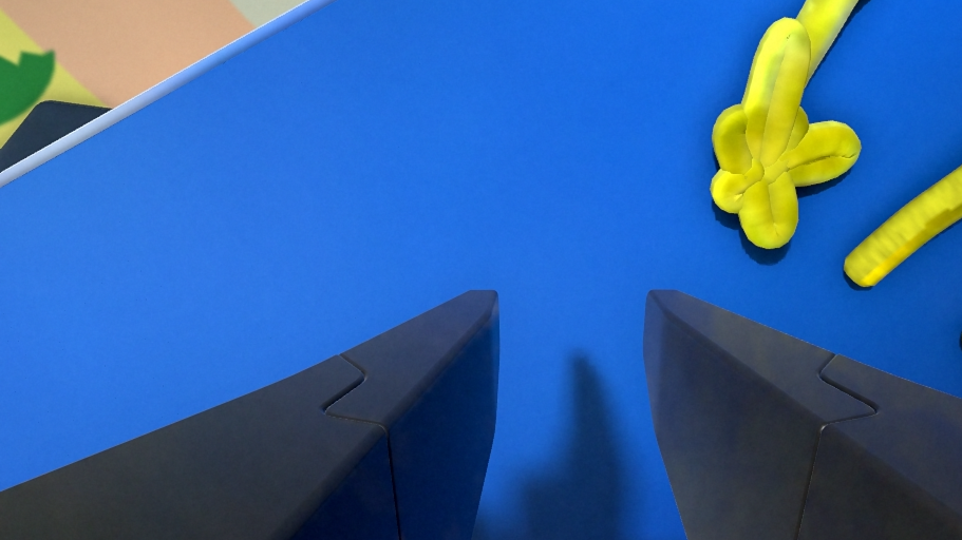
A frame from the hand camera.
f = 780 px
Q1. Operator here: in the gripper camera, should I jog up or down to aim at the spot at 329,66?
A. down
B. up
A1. B. up

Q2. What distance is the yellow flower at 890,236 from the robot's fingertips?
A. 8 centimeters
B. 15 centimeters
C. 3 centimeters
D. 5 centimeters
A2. A. 8 centimeters

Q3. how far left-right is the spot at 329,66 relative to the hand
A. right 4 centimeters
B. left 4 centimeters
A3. B. left 4 centimeters

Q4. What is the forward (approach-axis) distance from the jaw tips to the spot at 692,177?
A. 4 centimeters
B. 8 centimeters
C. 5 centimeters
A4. C. 5 centimeters

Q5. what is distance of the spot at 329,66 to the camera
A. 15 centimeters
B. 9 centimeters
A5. A. 15 centimeters

